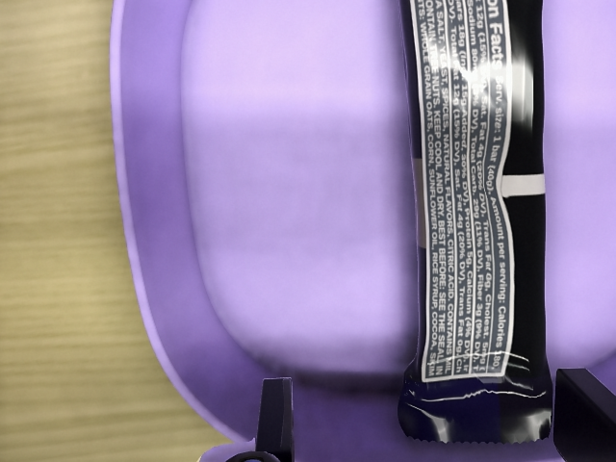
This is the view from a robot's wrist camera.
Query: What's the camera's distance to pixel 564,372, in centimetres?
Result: 15.7
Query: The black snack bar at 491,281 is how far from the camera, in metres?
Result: 0.188
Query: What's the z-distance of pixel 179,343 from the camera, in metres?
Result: 0.192
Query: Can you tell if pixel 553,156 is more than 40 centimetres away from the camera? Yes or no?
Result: no
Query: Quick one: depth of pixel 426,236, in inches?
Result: 7.5
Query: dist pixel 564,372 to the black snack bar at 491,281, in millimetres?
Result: 38
